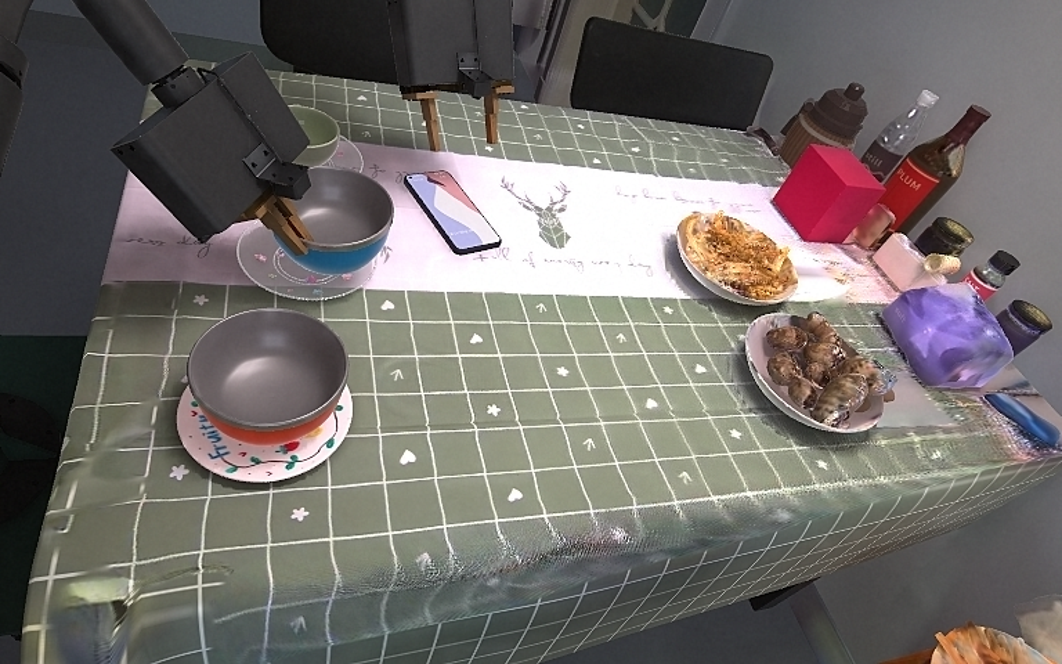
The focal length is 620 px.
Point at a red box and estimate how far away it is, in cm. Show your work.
Location: (828, 176)
Edge pixels: (795, 230), (856, 157)
Apparent span = √((856 − 795)² + (230 − 157)²) = 95 px
Actual span ≈ 15.1 cm
Depth = focal length × actual span / apparent span = 620 × 15.1 / 95 = 98.5 cm
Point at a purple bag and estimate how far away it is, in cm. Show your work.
Location: (946, 345)
Edge pixels: (921, 287), (978, 387)
Apparent span = √((978 − 921)² + (387 − 287)²) = 115 px
Actual span ≈ 15.9 cm
Depth = focal length × actual span / apparent span = 620 × 15.9 / 115 = 85.7 cm
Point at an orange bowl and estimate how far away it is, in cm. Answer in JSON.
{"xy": [237, 372], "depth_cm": 54.8}
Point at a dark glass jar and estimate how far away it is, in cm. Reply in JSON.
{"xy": [942, 241], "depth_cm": 98.8}
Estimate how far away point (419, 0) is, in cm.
65.4
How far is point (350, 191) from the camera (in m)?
0.68
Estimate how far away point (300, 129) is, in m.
0.57
